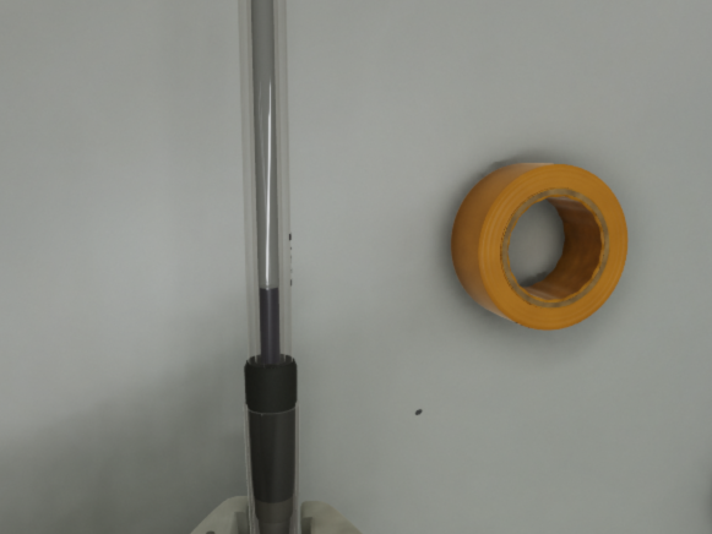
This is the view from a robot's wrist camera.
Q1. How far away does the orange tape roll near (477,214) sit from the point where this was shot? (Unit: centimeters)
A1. Close to 18.6 cm.

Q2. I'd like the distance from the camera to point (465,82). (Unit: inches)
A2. About 7.6 in.

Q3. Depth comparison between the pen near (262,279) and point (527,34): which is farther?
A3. I think point (527,34).

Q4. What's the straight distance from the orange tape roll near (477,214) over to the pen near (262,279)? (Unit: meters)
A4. approx 0.069 m

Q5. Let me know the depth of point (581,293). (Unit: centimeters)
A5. It's 19.2 cm away.

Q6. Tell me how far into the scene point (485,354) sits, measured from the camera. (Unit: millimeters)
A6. 207 mm or so.

